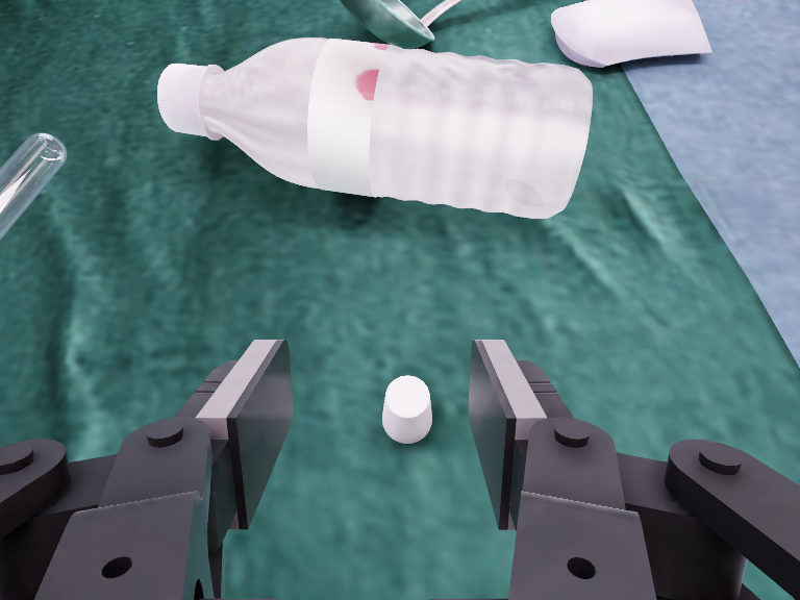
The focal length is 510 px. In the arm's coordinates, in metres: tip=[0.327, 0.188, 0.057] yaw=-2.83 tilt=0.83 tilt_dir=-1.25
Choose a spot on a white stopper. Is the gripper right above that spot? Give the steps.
White stopper: pixel (406, 409)
Going straight down, the gripper lands at: (389, 473)
Error right in the image ≈ 0.007 m
Error up in the image ≈ 0.016 m
Image right, in the arm's axes = (cos(yaw), sin(yaw)) = (cos(-2.83), sin(-2.83)) = (-0.952, -0.307)
Image up, in the arm's axes = (-sin(yaw), cos(yaw)) = (0.307, -0.952)
Move = error right * image right + error up * image up = 0.007 * (-0.952, -0.307) + 0.016 * (0.307, -0.952) = (-0.002, -0.017) m
Target = tip + move = (0.327, 0.188) + (-0.002, -0.017) = (0.325, 0.171) m
Distance to move = sqrt((-0.002)^2 + (-0.017)^2) = 0.017 m
Lined up (within 0.02 m)? 0.017 < 0.02, so yes
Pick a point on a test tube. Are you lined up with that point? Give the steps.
Test tube: pixel (43, 160)
Going straight down, the gripper lands at: (389, 473)
Error right in the image ≈ -0.177 m
Error up in the image ≈ 0.149 m
Image right, in the arm's axes = (cos(yaw), sin(yaw)) = (cos(-2.83), sin(-2.83)) = (-0.952, -0.307)
Image up, in the arm's axes = (-sin(yaw), cos(yaw)) = (0.307, -0.952)
Move = error right * image right + error up * image up = -0.177 * (-0.952, -0.307) + 0.149 * (0.307, -0.952) = (0.214, -0.088) m
Target = tip + move = (0.327, 0.188) + (0.214, -0.088) = (0.541, 0.100) m
Distance to move = sqrt(0.214^2 + (-0.088)^2) = 0.231 m
Lined up (within 0.02 m)? 0.231 >= 0.02, so no
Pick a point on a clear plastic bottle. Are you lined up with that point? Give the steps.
Clear plastic bottle: pixel (369, 146)
Going straight down, the gripper lands at: (389, 473)
Error right in the image ≈ -0.009 m
Error up in the image ≈ 0.123 m
Image right, in the arm's axes = (cos(yaw), sin(yaw)) = (cos(-2.83), sin(-2.83)) = (-0.952, -0.307)
Image up, in the arm's axes = (-sin(yaw), cos(yaw)) = (0.307, -0.952)
Move = error right * image right + error up * image up = -0.009 * (-0.952, -0.307) + 0.123 * (0.307, -0.952) = (0.046, -0.114) m
Target = tip + move = (0.327, 0.188) + (0.046, -0.114) = (0.373, 0.074) m
Distance to move = sqrt(0.046^2 + (-0.114)^2) = 0.123 m
Lined up (within 0.02 m)? 0.123 >= 0.02, so no
